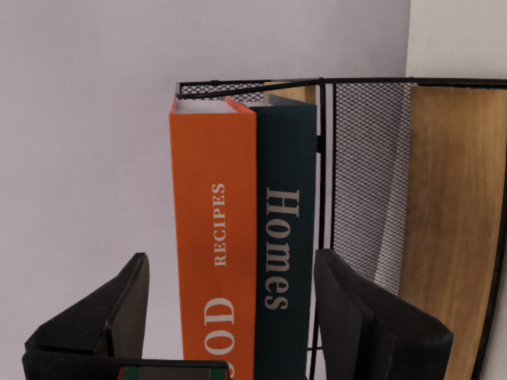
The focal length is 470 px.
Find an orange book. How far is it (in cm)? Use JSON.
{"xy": [217, 246], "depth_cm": 22.7}
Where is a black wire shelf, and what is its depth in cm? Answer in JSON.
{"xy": [458, 178], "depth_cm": 35.6}
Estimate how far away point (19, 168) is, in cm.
53.8
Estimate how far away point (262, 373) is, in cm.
27.9
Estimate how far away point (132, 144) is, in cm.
53.9
